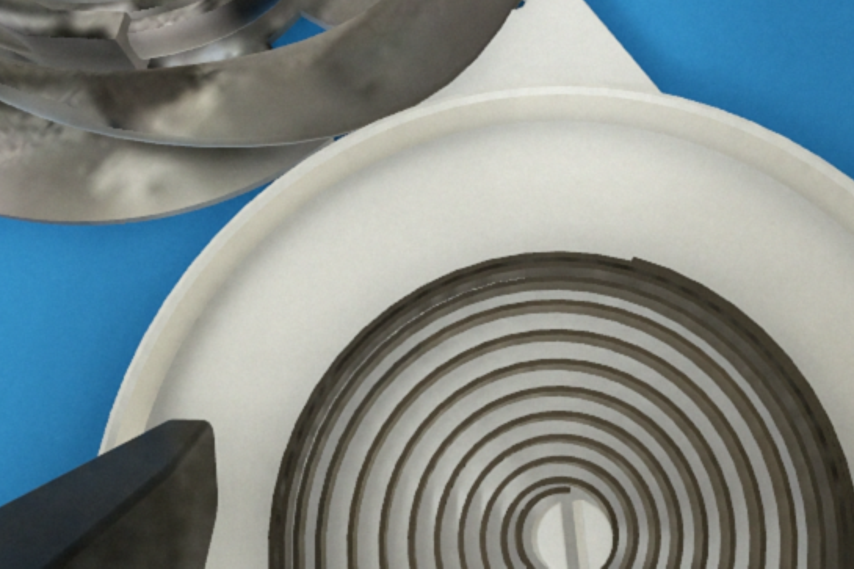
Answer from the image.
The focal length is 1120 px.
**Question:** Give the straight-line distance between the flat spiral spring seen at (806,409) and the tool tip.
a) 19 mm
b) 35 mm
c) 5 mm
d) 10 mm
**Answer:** b

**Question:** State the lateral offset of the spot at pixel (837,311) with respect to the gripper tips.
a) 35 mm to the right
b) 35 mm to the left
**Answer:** a

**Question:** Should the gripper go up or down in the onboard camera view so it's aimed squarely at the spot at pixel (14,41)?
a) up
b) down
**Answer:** a

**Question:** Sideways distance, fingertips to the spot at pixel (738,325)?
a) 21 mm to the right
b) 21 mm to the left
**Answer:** a

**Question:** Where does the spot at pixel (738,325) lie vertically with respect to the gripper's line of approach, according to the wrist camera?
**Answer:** 6 mm up

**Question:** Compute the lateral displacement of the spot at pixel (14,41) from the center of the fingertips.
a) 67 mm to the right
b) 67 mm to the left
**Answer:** b

